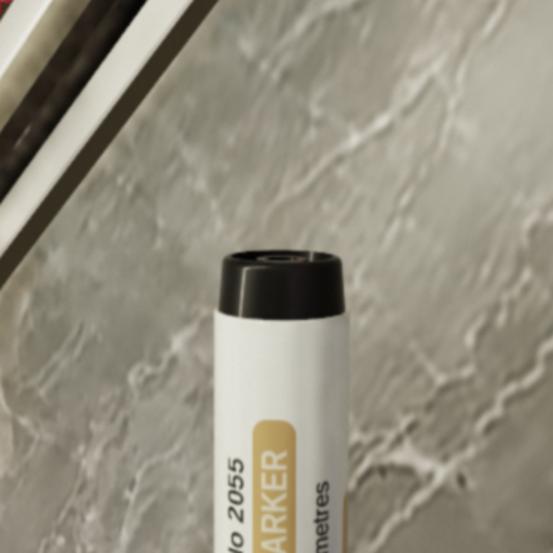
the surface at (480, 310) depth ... 186 millimeters
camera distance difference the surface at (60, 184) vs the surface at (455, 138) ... 89 millimeters
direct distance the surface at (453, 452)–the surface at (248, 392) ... 79 millimeters
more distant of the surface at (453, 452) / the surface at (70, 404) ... the surface at (70, 404)
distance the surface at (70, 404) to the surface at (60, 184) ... 56 millimeters
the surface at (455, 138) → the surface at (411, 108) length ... 9 millimeters
